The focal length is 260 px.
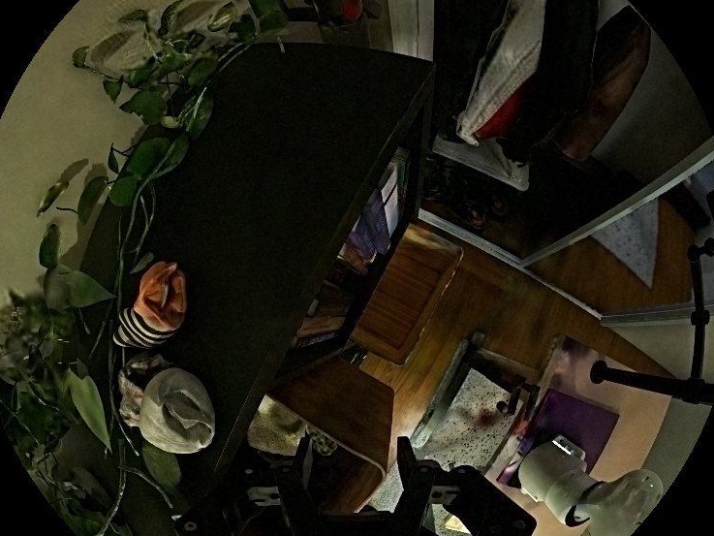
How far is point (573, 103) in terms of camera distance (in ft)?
1.632

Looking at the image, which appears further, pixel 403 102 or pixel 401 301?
pixel 401 301

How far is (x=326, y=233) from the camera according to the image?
0.661 feet

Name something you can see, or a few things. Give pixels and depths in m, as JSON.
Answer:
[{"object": "balled-up socks", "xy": [188, 424], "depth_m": 0.165}, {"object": "dark book", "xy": [401, 159], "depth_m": 0.354}, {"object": "green plant", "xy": [77, 286], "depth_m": 0.148}]

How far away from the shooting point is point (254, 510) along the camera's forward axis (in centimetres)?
8.7

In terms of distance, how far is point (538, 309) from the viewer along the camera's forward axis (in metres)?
1.458

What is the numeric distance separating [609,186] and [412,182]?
4.772 ft

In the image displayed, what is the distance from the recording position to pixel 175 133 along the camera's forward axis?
0.267 metres

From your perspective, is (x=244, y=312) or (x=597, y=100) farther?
(x=597, y=100)

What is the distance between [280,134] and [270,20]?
9.36 inches

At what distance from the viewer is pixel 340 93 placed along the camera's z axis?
9.04 inches

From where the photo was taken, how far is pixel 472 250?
1605 mm

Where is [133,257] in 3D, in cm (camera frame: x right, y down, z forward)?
(-26.9, -1.3, 23.8)

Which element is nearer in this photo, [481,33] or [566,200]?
[481,33]

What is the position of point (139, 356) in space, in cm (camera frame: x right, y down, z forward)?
(-23.2, 9.4, 20.5)

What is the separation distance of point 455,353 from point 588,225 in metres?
1.052

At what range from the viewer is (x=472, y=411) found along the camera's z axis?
4.589ft

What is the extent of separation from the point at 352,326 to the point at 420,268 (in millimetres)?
434
